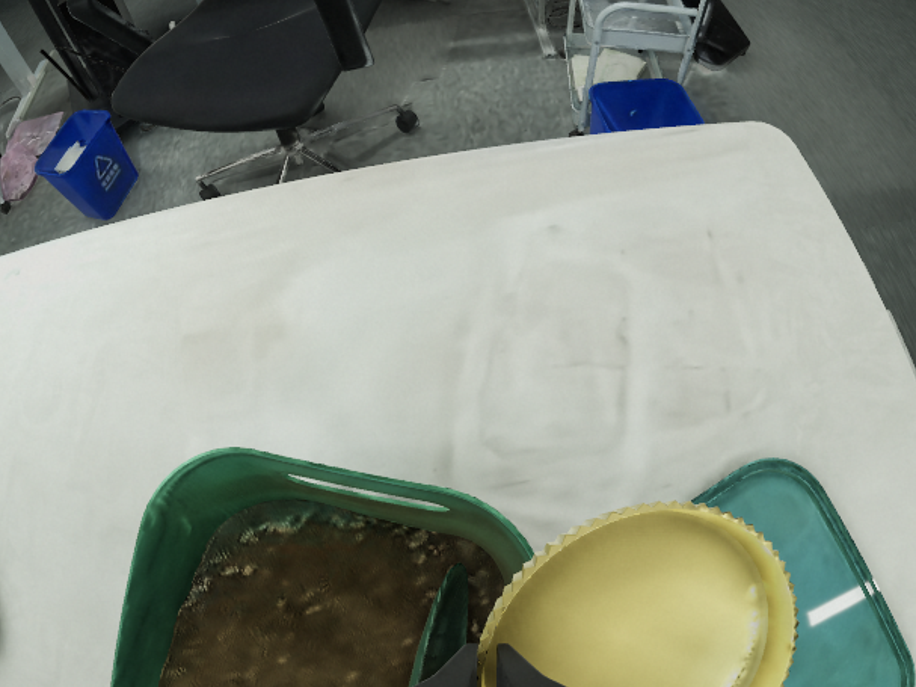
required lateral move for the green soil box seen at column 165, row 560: left
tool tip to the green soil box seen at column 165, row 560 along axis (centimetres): 7.8
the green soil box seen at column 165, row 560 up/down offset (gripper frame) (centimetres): 2.1 down
